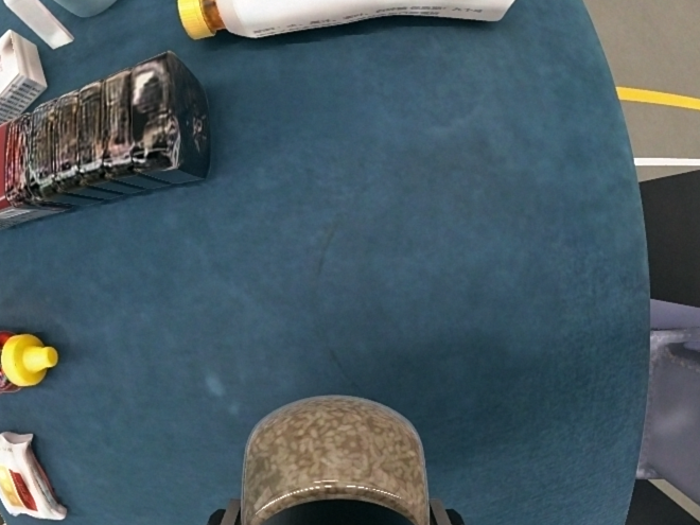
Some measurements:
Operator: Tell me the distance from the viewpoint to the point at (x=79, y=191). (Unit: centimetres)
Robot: 18.6
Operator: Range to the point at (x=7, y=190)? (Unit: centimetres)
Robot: 16.8
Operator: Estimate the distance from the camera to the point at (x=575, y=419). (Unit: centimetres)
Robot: 24.7
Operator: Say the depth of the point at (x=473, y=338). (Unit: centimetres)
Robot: 24.3
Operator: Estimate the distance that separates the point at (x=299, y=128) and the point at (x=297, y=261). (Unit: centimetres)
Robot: 8.6
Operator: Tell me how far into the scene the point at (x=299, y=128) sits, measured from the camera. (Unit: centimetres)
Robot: 23.7
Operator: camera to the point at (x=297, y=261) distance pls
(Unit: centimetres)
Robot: 24.0
